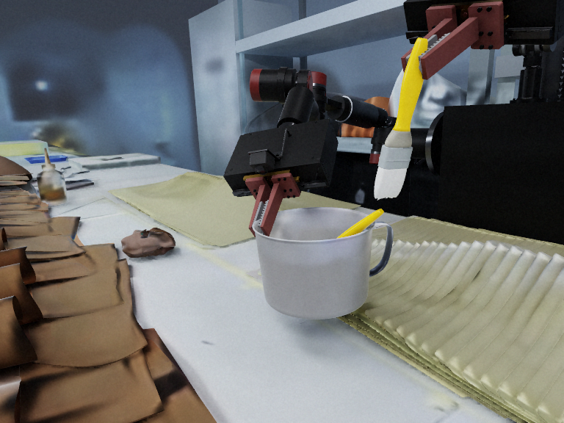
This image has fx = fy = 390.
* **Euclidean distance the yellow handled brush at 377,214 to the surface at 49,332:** 42.5 cm
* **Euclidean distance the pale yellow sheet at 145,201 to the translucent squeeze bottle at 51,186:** 33.1 cm
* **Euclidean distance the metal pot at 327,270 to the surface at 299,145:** 18.6 cm
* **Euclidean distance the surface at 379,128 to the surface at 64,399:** 98.4 cm
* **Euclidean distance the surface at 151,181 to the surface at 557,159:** 147.9 cm
